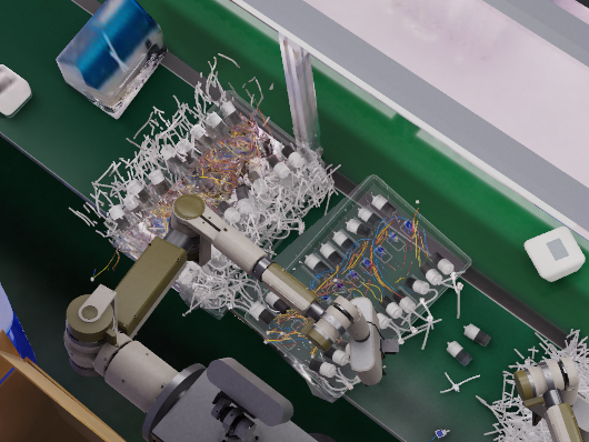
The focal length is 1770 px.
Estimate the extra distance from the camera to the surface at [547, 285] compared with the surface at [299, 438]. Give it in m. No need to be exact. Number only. 0.7
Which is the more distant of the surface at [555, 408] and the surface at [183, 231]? surface at [183, 231]
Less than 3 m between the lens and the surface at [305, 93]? no
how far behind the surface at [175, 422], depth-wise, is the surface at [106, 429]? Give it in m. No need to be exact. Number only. 0.7
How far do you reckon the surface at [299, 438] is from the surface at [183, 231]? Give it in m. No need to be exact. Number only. 0.6
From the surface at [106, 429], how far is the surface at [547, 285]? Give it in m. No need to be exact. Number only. 1.0
